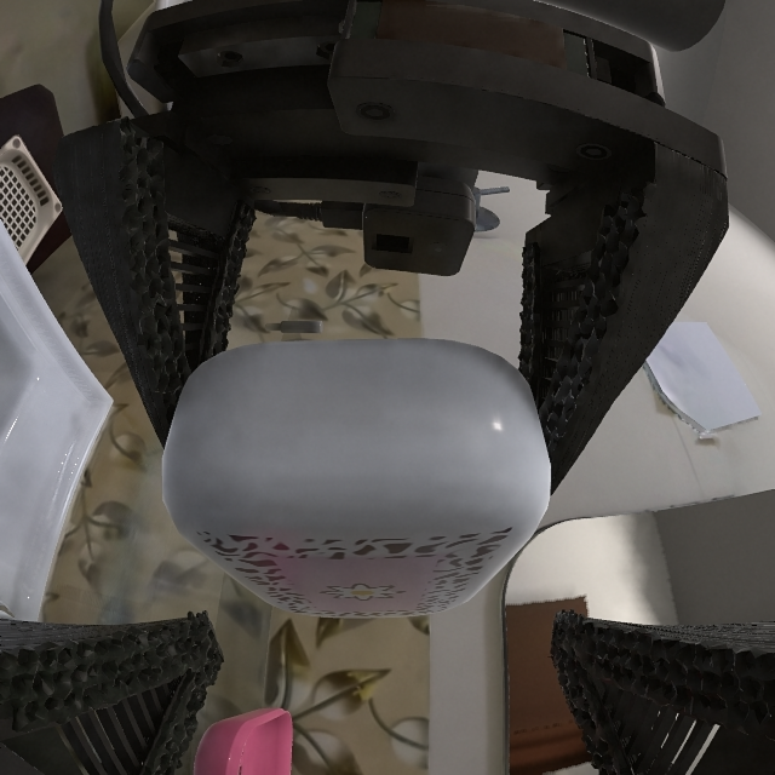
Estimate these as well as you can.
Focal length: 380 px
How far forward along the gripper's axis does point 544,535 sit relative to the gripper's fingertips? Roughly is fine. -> Point 544,535 is 20 centimetres ahead.
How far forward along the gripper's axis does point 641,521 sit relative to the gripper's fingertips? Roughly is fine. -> Point 641,521 is 21 centimetres ahead.
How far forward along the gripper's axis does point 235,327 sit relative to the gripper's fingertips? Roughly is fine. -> Point 235,327 is 36 centimetres ahead.
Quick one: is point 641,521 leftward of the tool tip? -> No
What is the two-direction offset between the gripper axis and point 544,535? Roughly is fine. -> You'd move 13 centimetres to the right and 4 centimetres down.
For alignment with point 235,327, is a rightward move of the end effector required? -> No
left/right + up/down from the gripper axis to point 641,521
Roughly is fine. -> The alignment correction needed for point 641,521 in the tool frame is 23 centimetres to the right and 4 centimetres down.
